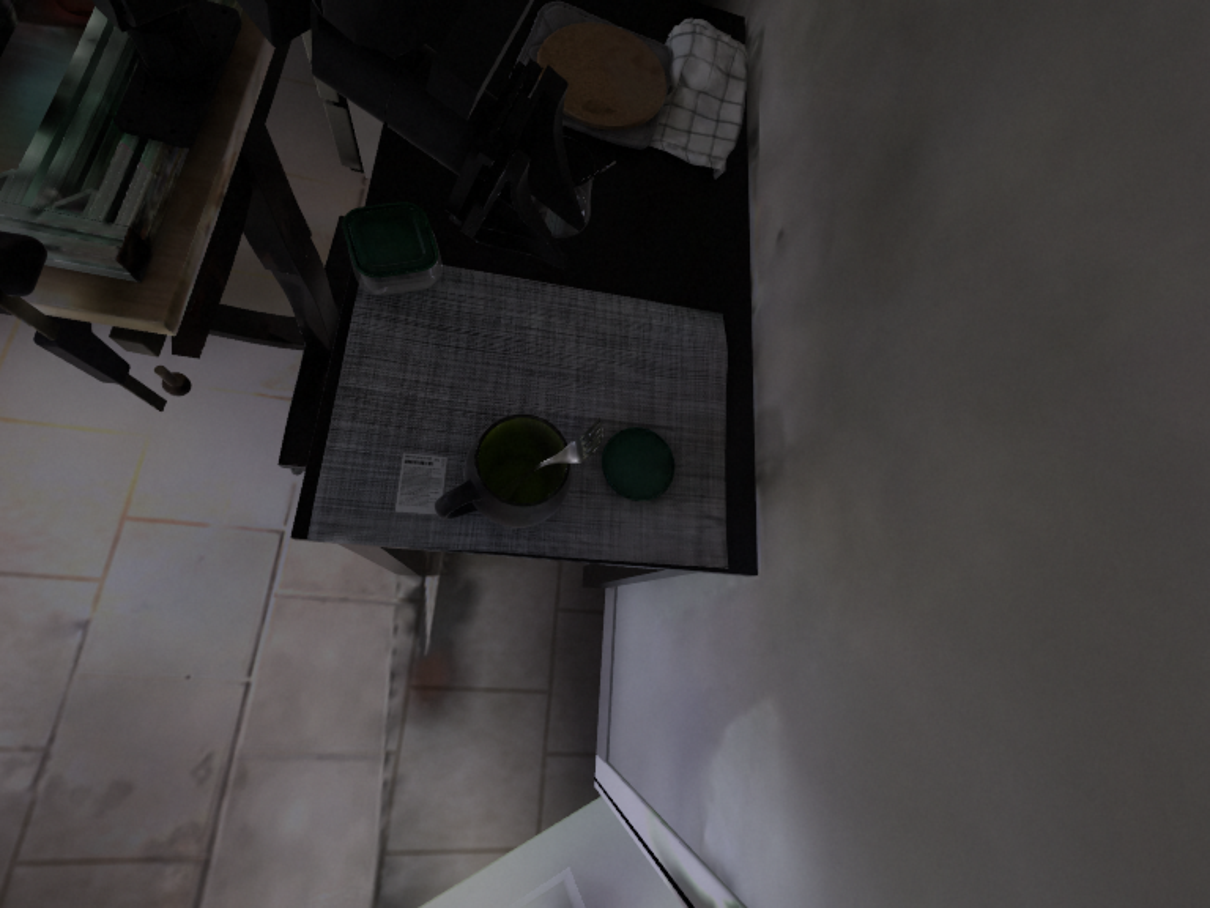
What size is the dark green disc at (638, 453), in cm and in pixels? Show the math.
Actual size: about 8.8 cm
Opposite edges: (638, 427), (638, 500)
Apparent size = 500 - 427 = 73 px
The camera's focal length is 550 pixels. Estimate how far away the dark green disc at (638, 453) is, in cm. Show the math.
Depth = focal length * actual size / apparent size = 550 * 8.8 / 73 = 66.3 cm
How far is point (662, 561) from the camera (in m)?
0.612
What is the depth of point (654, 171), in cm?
76.5
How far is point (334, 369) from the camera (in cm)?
58.7
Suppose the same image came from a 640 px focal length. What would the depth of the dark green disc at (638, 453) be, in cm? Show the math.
Depth = focal length * actual size / apparent size = 640 * 8.8 / 73 = 77.2 cm
